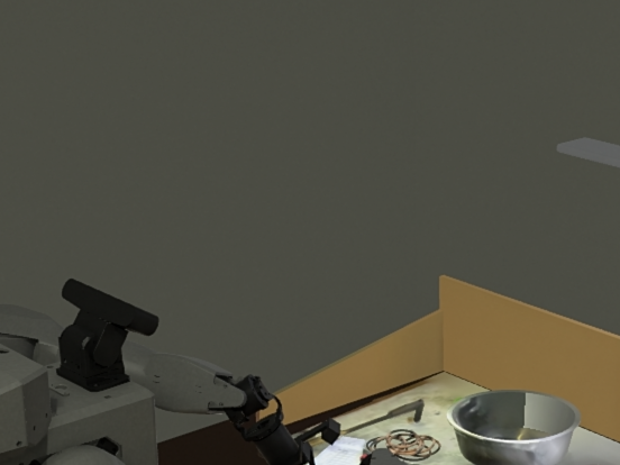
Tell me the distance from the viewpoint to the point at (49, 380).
Approximately 2.38 m

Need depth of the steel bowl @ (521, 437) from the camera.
Approximately 3.16 m

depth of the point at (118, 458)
Approximately 2.33 m

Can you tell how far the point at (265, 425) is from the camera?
Approximately 2.83 m

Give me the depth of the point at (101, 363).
Approximately 2.34 m

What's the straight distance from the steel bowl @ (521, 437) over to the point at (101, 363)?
Approximately 1.08 m

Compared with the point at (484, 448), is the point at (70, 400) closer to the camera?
Yep

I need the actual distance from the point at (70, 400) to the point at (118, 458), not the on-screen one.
Approximately 0.10 m

